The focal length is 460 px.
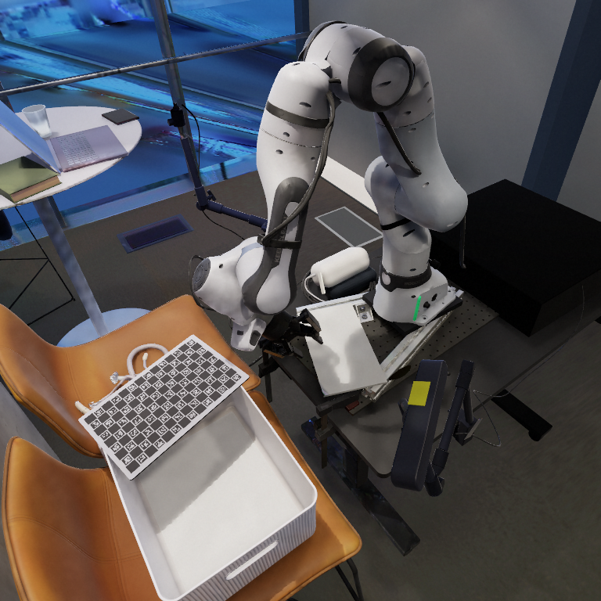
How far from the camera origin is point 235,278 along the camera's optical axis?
0.902 m

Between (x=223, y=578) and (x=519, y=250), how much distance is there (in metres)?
1.079

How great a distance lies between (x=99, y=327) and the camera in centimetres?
215.4

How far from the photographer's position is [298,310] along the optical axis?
1258 millimetres

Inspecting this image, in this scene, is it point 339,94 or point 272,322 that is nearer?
point 339,94

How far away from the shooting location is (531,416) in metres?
1.805

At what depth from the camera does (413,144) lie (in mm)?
852

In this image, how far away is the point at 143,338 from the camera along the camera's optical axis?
134.2 centimetres

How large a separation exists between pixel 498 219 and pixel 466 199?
0.545m

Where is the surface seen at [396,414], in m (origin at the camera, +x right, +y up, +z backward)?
(0.218, -0.258, -1.045)

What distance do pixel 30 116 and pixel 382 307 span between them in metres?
1.405

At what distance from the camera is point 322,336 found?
1170mm

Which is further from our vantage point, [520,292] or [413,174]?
[520,292]

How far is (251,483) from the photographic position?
98.0 cm

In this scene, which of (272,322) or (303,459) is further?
(303,459)

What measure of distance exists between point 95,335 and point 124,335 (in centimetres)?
116.2

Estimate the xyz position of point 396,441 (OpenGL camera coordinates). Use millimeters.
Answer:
(207, -305, -994)
